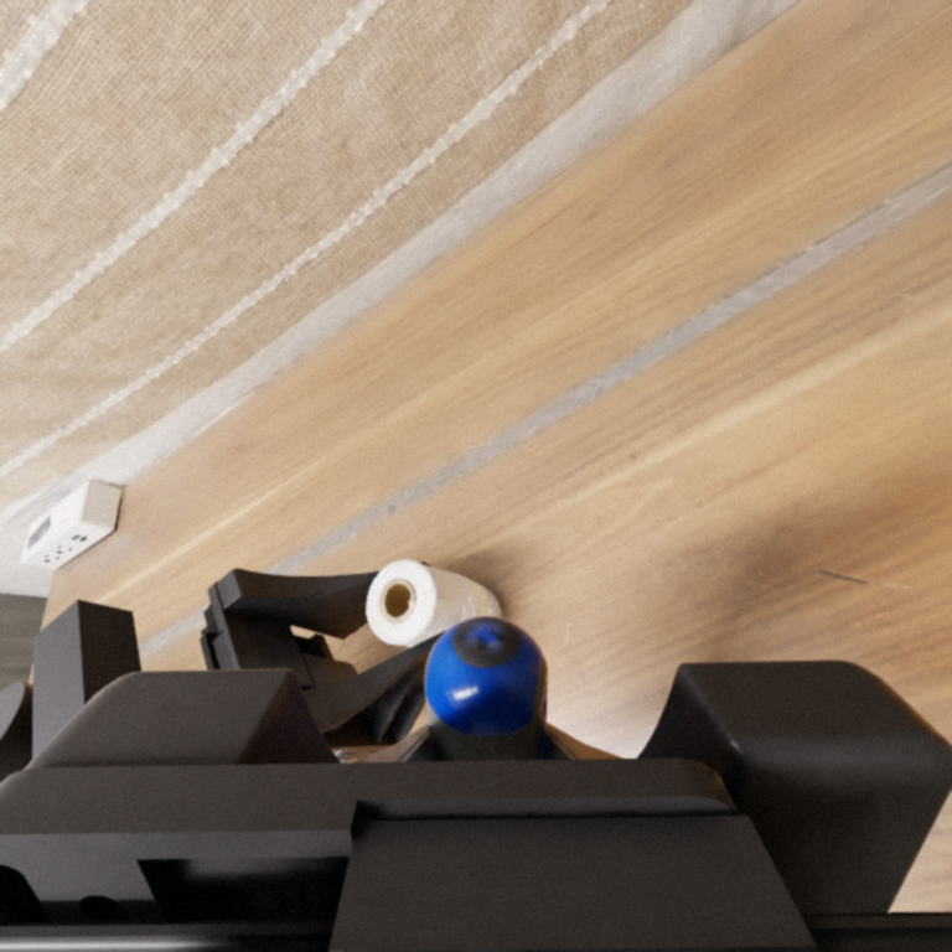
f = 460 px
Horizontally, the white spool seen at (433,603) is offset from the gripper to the left.
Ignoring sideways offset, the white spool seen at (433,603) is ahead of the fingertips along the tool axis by 4.2 inches.
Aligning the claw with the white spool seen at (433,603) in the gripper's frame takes 1.0 inches to the left and 1.2 inches down.
